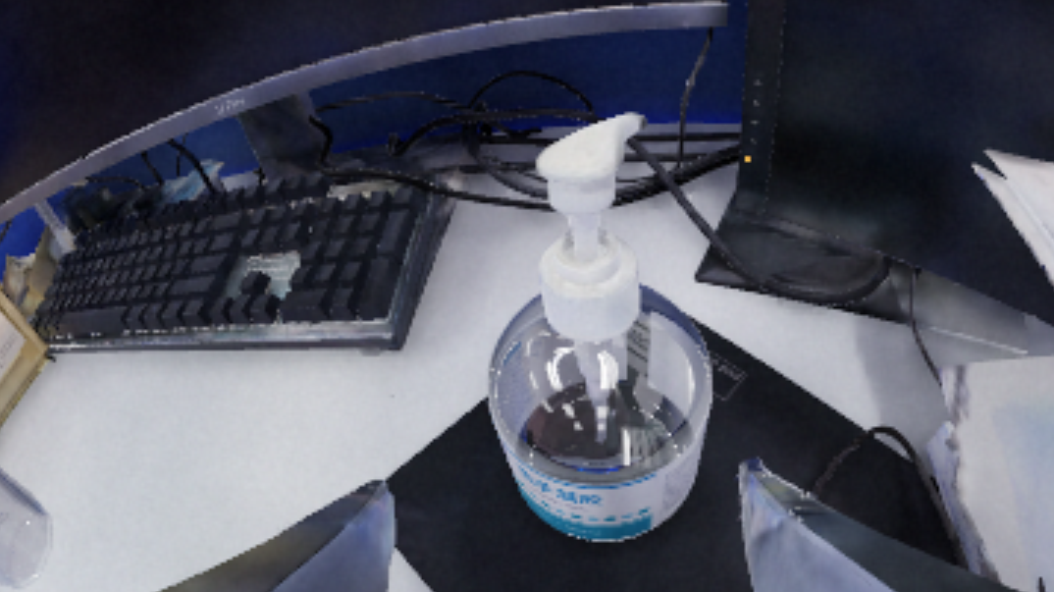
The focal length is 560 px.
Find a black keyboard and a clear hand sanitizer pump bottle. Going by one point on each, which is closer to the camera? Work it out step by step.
Black keyboard: pixel (369, 248), depth ≈ 31.8 cm
Clear hand sanitizer pump bottle: pixel (622, 475), depth ≈ 18.6 cm
Depths: 18.6 < 31.8
Closer: clear hand sanitizer pump bottle
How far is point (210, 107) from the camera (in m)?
0.284
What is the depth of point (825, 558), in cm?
6.5
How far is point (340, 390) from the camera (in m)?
0.316
